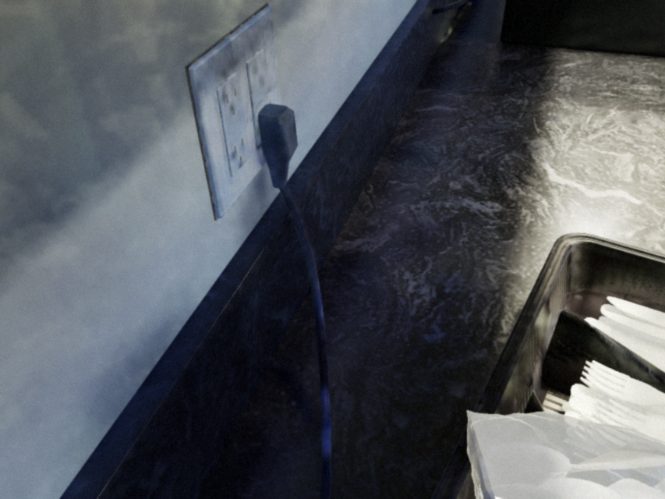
Straight-line distance, the disposable fork seen at x=638, y=391 to the disposable knife seen at x=640, y=310? Answer in a sentence.
=> Taking depth into account, the disposable fork seen at x=638, y=391 and the disposable knife seen at x=640, y=310 are 9.4cm apart.
Straight-line distance, the surface at x=503, y=404 to the surface at x=589, y=247? Answer in a sentence.
=> Taking depth into account, the surface at x=503, y=404 and the surface at x=589, y=247 are 18.2cm apart.
Straight-line distance, the surface at x=331, y=100 to the surface at x=584, y=334? Answer in a sentence.
=> Taking depth into account, the surface at x=331, y=100 and the surface at x=584, y=334 are 32.5cm apart.
